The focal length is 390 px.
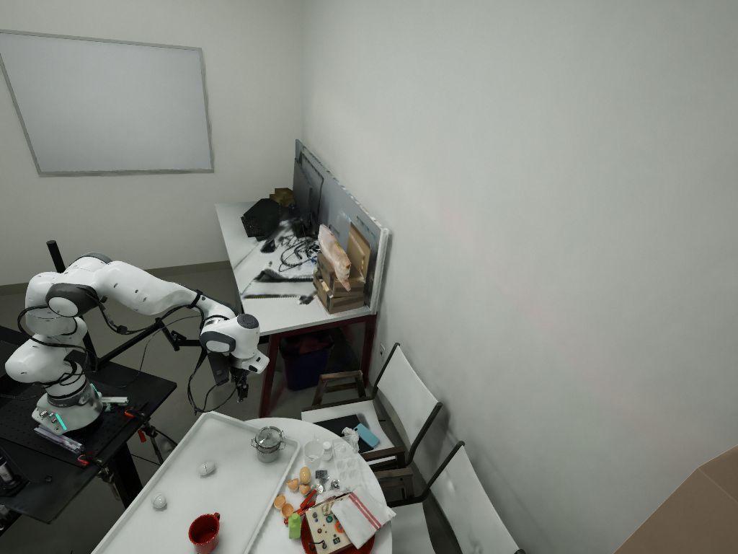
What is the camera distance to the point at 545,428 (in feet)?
4.444

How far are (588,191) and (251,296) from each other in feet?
6.319

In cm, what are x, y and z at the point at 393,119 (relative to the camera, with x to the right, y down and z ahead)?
(12.5, -81.3, 201.8)

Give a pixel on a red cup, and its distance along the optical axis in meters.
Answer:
[199, 531], 1.301 meters

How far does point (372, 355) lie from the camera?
269.4cm

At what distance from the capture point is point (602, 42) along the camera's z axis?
100.4cm

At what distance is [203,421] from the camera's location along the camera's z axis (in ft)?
5.403

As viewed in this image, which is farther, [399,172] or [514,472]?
[399,172]

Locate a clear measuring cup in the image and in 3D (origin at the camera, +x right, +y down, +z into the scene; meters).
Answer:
(316,453), at (-0.214, 0.711, 1.578)

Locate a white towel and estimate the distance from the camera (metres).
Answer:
(352,511), 1.345 metres

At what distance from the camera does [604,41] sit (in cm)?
99.9

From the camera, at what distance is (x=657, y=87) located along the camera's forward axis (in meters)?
0.904

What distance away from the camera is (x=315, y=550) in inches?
50.58

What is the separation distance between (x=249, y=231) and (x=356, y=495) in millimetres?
2233

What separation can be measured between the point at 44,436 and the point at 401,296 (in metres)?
1.623

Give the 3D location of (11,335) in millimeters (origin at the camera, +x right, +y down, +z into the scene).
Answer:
(-1633, 268, 1784)

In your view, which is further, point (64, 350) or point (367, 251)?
point (367, 251)

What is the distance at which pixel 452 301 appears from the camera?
1756mm

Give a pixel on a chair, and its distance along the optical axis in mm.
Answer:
(411, 412), 1997 mm

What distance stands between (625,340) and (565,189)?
0.455 meters
